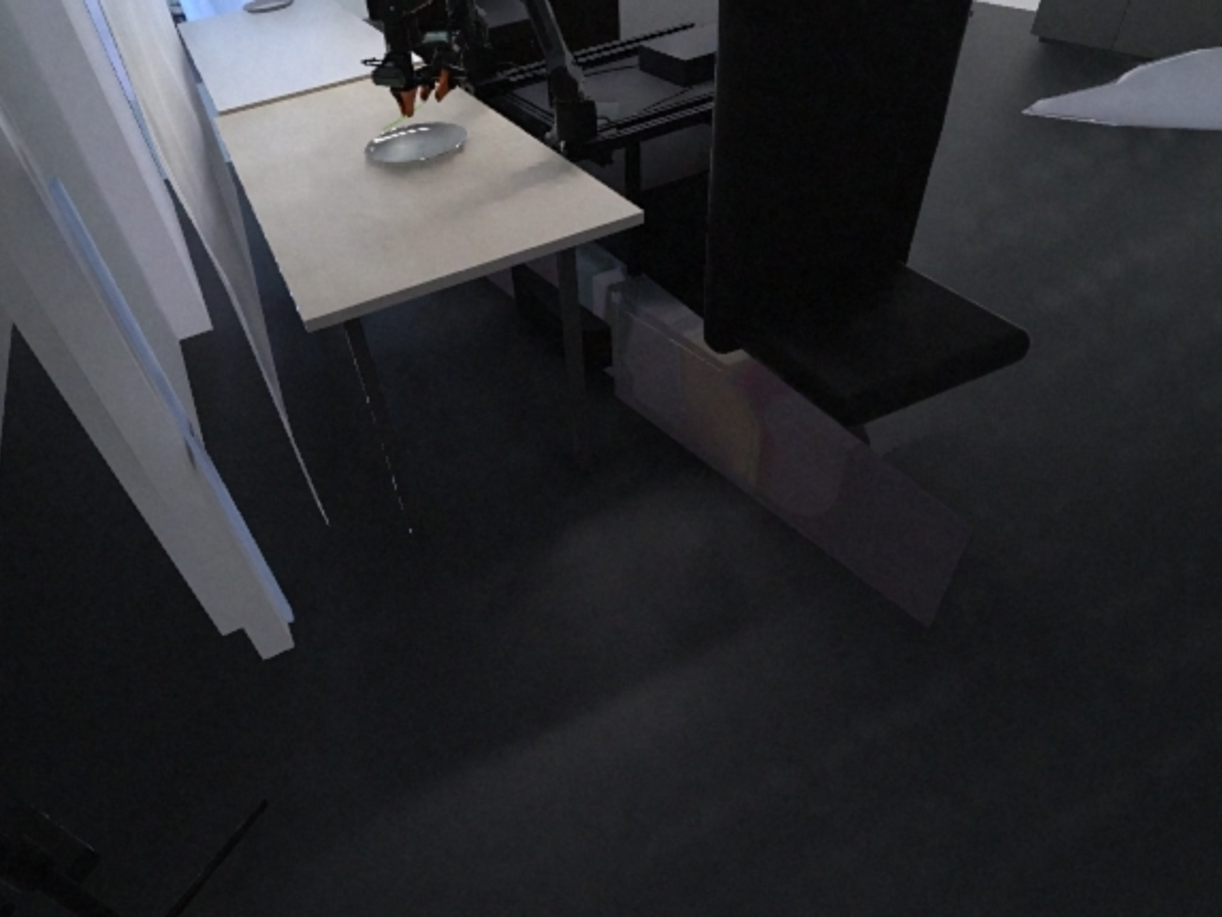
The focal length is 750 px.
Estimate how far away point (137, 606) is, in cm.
189.9
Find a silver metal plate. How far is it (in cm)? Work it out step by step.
Position in the image: (387, 150)
Edges: (364, 150), (467, 137)
Apparent size = √((467 - 364)² + (150 - 137)²) = 104 px
Actual size ≈ 26.5 cm
Depth = focal length · actual size / apparent size = 750 · 26.5 / 104 = 191.1 cm
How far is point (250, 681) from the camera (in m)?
1.70
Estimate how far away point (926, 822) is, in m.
1.31
